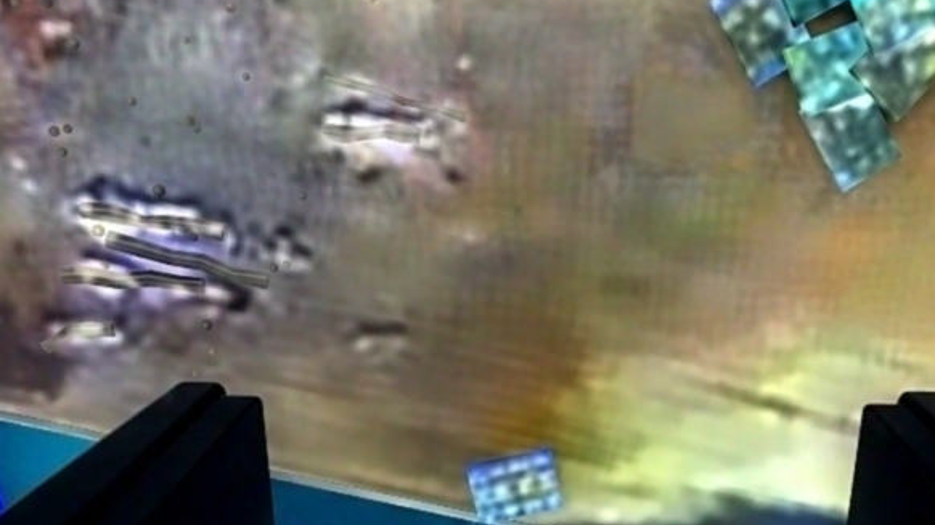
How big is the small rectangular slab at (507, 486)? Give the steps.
True span ≈ 1.0 cm
Edge pixels: (472, 494), (557, 477)
Apparent span = √((557 − 472)² + (494 − 477)²) = 87 px
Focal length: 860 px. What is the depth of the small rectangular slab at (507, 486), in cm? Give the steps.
Depth = focal length × true span / apparent span = 860 × 1.0 / 87 = 9.9 cm
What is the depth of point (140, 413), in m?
0.063
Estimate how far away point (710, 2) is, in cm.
8.8
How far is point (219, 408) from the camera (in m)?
0.066
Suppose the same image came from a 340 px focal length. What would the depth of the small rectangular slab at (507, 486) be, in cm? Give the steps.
Depth = focal length × true span / apparent span = 340 × 1.0 / 87 = 3.9 cm
